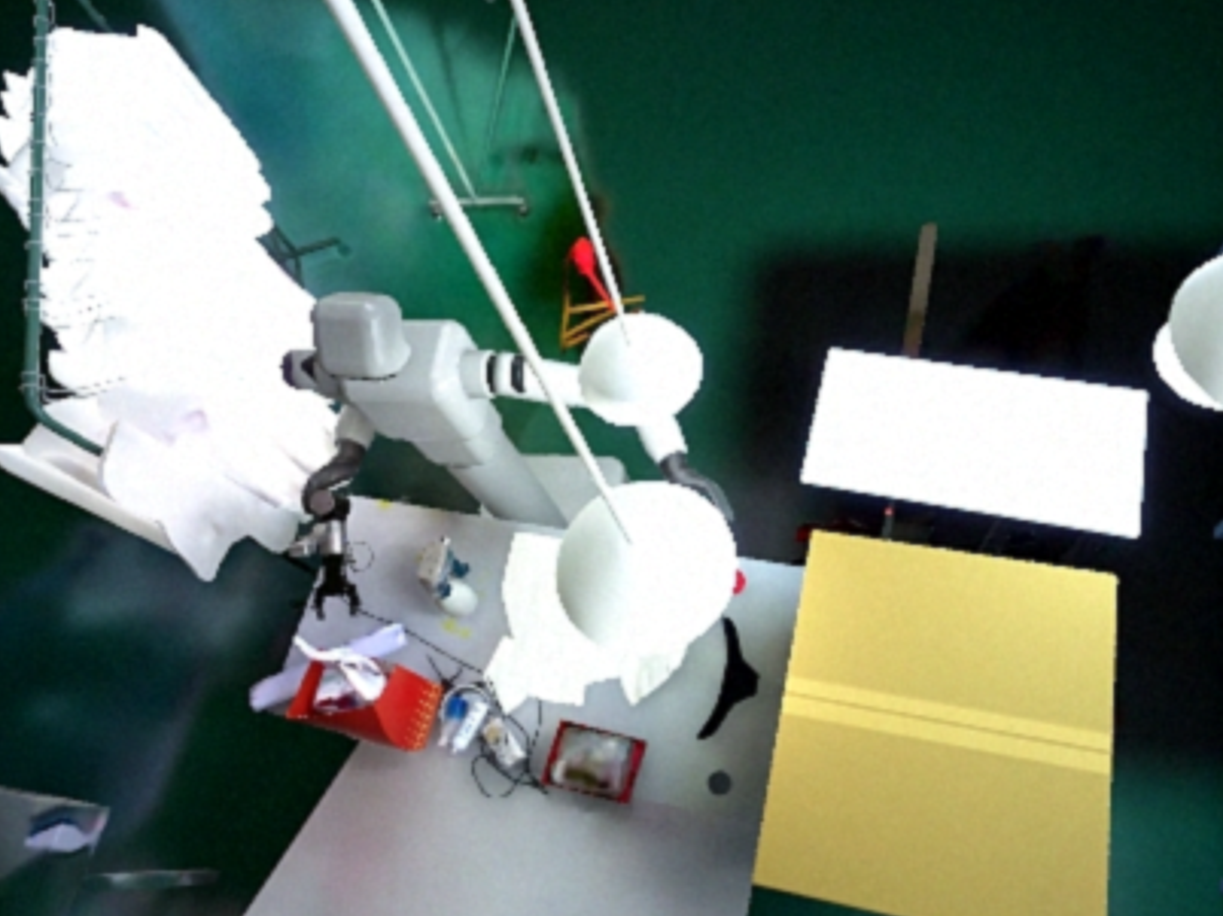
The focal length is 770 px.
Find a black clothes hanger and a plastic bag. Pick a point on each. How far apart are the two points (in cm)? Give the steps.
Black clothes hanger: pixel (740, 671), depth ≈ 185.6 cm
Plastic bag: pixel (606, 768), depth ≈ 175.4 cm
Offset across the image ≈ 37.0 cm
Depth offset = 185.6 - 175.4 = 10.2 cm
Straight-line distance = sqrt(offset across the image^2 + depth offset^2) = sqrt(37.0^2 + 10.2^2) = 38.4 cm
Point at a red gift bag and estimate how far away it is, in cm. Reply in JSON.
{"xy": [409, 707], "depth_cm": 177.9}
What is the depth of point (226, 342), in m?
1.909
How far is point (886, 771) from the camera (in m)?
1.186
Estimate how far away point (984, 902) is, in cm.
111.0
